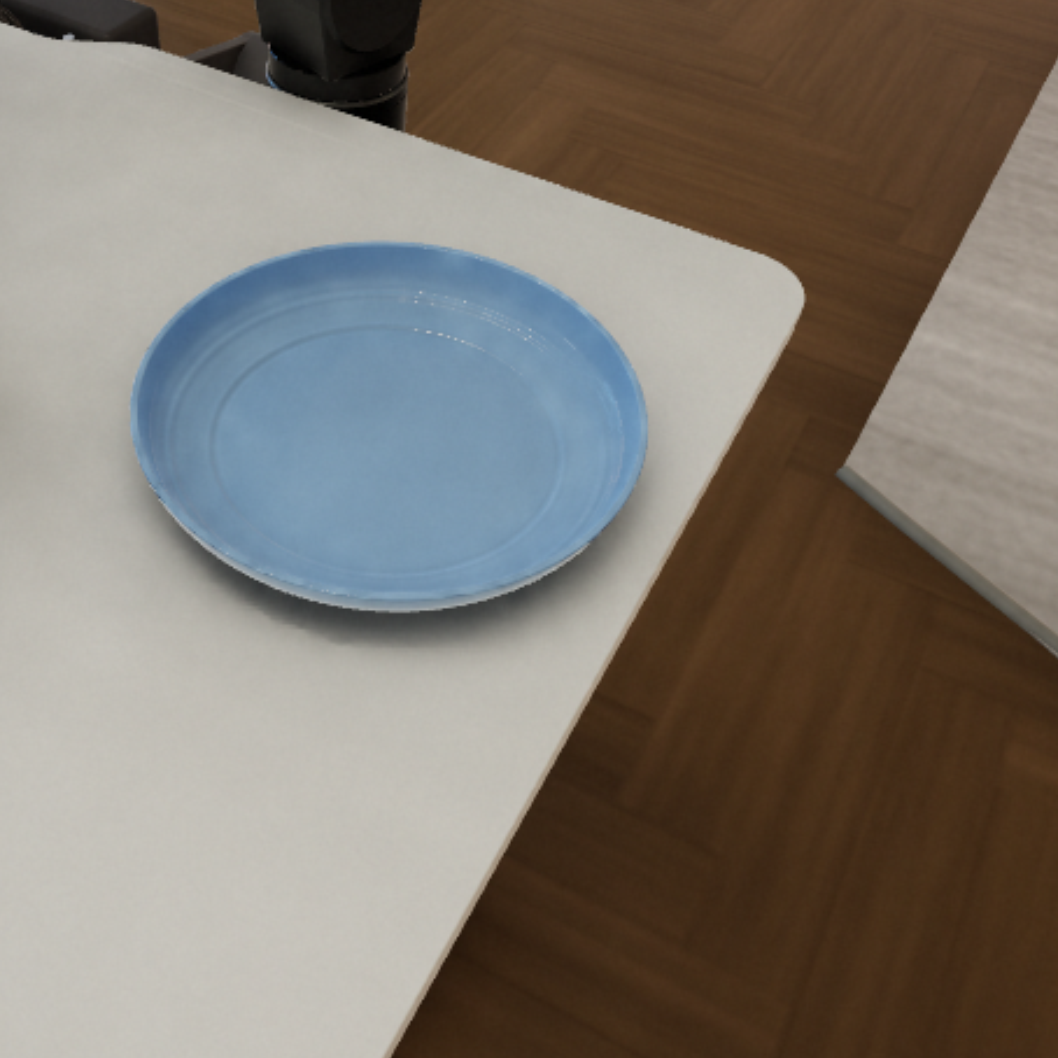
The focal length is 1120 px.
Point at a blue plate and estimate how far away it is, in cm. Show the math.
Location: (460, 469)
Opposite edges: (130, 425), (647, 425)
Size in the image = 647 - 130 = 517 px
Physical size ~ 19.6 cm
Depth = focal length * physical size / size in the image = 1120 * 19.6 / 517 = 42.5 cm
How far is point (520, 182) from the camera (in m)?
0.560
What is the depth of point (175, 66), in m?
0.618
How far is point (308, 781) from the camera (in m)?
0.357
